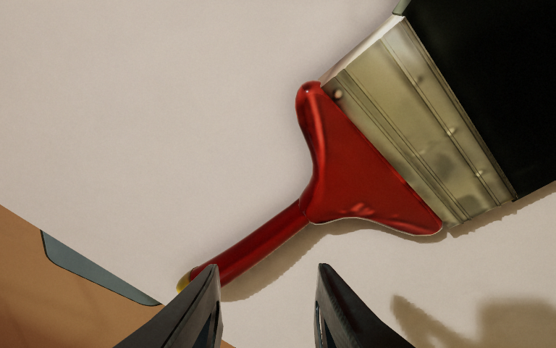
Can you tell me how I should move the hand, sideways, vertically and forward or back, to get to pixel (253, 316) (centimeters)? Roughly is fine.
Head 1 cm to the left, 10 cm down and 6 cm forward.

Tell me the distance from the camera to pixel (544, 28). Use centimeters. Roughly is fine.
8 cm or so.

Would pixel (418, 303) remain out ahead of the end effector after it moves 2 cm forward?
Yes.

